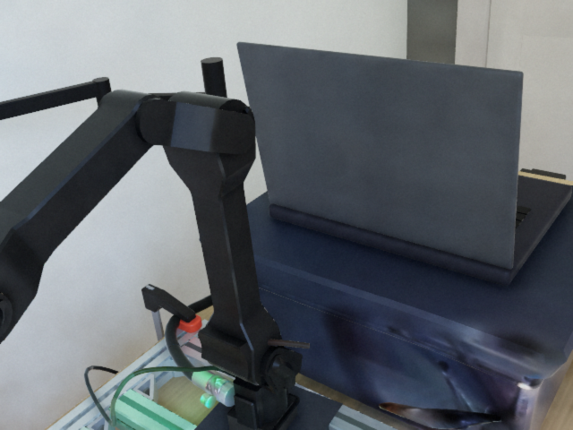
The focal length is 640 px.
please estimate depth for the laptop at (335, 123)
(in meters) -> 0.8 meters.
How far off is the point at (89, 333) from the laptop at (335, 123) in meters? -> 0.8 meters.
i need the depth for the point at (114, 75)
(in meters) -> 1.2 meters.
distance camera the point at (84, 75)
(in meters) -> 1.2 meters.
